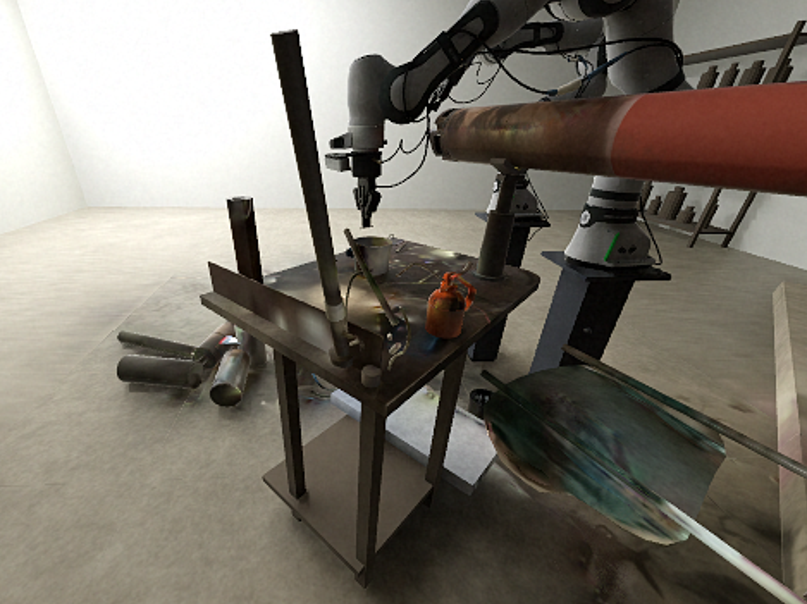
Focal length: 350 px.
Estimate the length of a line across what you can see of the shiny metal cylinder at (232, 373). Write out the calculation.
Real size ≈ 29.0 cm
Endpoints: (221, 406), (242, 349)
Apparent size = √((242 − 221)² + (406 − 349)²) = 61 px
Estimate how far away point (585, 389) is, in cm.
76.9
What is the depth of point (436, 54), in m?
0.676
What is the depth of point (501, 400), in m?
0.765
